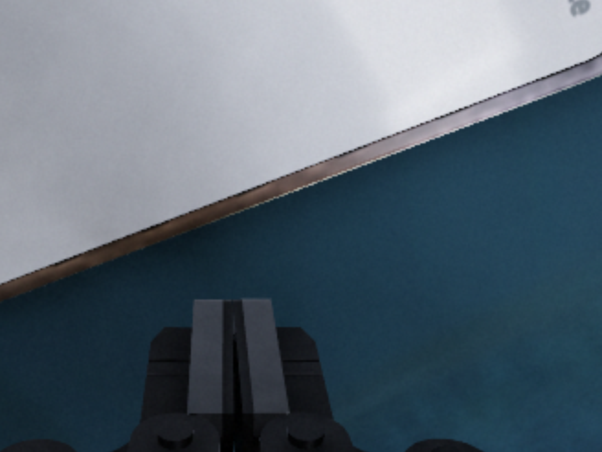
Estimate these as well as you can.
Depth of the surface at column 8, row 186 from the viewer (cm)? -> 17.9 centimetres
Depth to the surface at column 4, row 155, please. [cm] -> 17.6 centimetres
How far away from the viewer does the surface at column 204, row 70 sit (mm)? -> 174 millimetres
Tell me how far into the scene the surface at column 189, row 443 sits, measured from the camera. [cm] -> 12.5 centimetres
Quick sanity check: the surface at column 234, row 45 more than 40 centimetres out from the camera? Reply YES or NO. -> NO
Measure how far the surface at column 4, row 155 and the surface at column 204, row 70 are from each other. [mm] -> 41 millimetres
